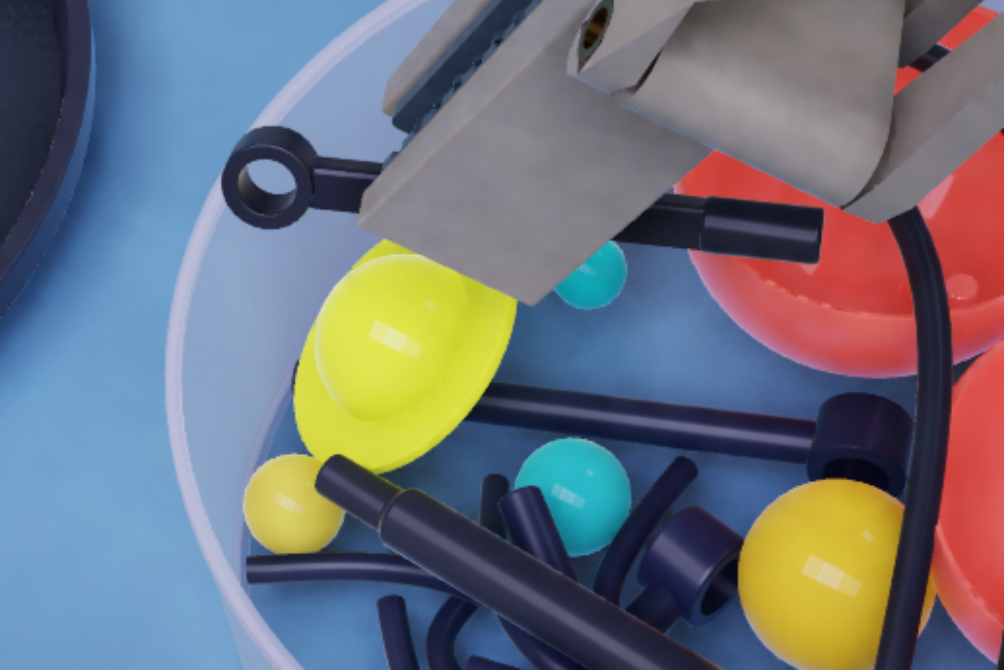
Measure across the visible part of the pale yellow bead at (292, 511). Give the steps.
Real size: about 1.1 cm
Endpoints: (270, 460), (310, 551)
Size in pixels = sqrt((310 - 270)^2 + (551 - 460)^2) = 99 px
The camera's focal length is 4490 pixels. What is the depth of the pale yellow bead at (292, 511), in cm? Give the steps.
Depth = focal length * real size / size in pixels = 4490 * 1.1 / 99 = 49.9 cm
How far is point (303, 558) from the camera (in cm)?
48.5
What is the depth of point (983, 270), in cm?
50.3
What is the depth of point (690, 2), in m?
0.372
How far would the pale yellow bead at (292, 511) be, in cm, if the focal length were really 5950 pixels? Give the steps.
Depth = focal length * real size / size in pixels = 5950 * 1.1 / 99 = 66.1 cm
